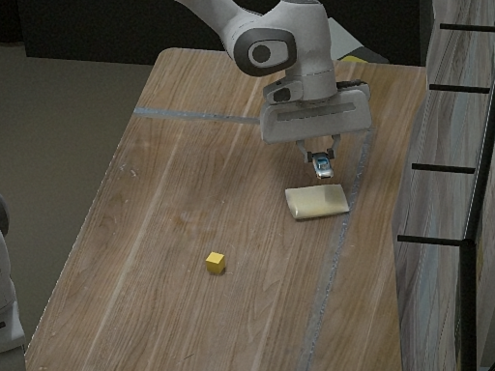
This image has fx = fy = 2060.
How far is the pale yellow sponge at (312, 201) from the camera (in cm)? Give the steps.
Real size ≈ 10.6 cm
Edges: (288, 204), (346, 198)
Size in pixels = √((346 - 288)² + (204 - 198)²) = 58 px
Depth = focal length × real size / size in pixels = 2060 × 10.6 / 58 = 376.5 cm
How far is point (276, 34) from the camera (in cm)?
361.8
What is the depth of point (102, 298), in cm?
359.5
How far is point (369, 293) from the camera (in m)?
3.545
